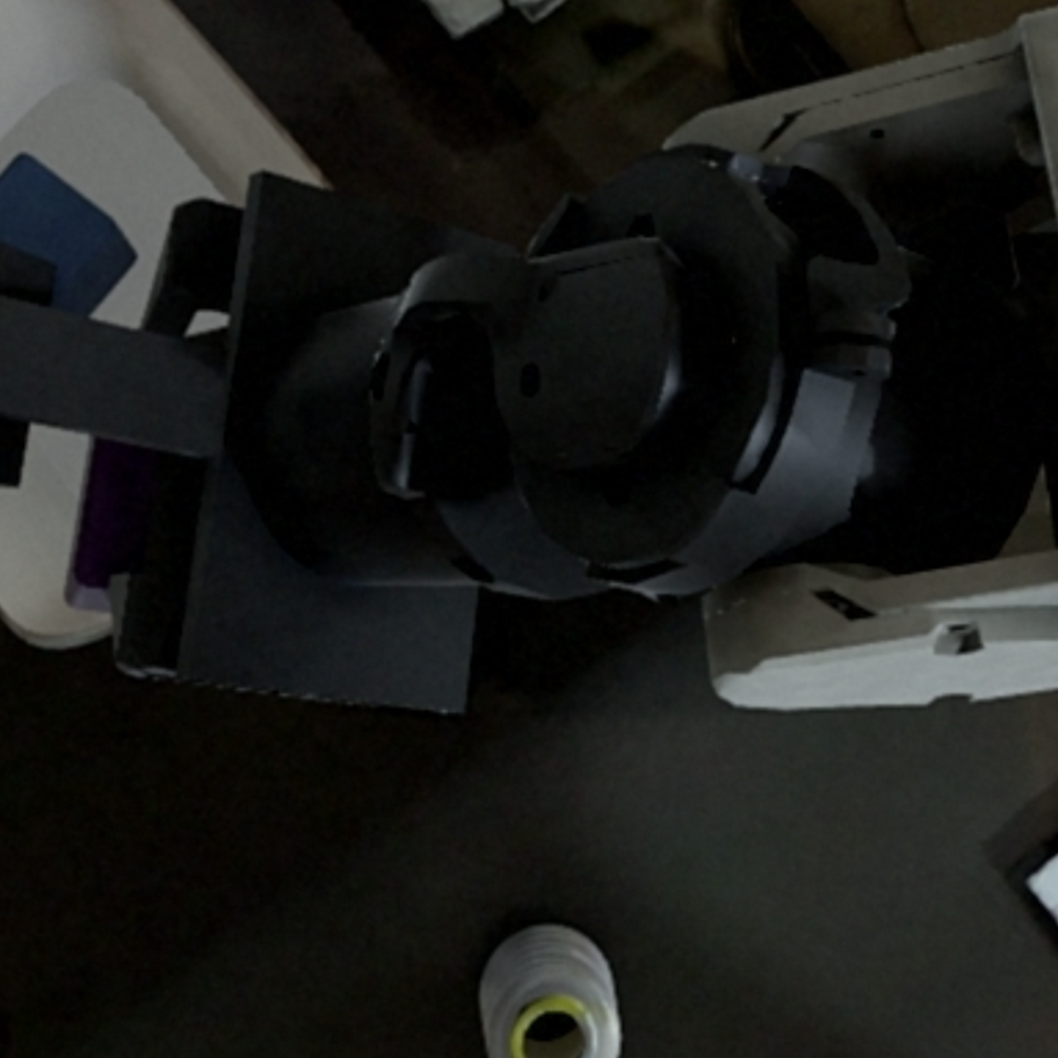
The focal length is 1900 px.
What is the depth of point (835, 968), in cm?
65.8
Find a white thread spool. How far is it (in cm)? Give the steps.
Pixel: (556, 959)
Endpoints: (483, 1028), (615, 1006)
Size in the image = √((615 - 483)² + (1028 - 1006)²) = 134 px
Real size ≈ 3.9 cm
Depth = focal length × real size / size in the image = 1900 × 3.9 / 134 = 55.3 cm
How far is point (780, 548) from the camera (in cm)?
27.1
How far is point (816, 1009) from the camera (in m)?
0.655
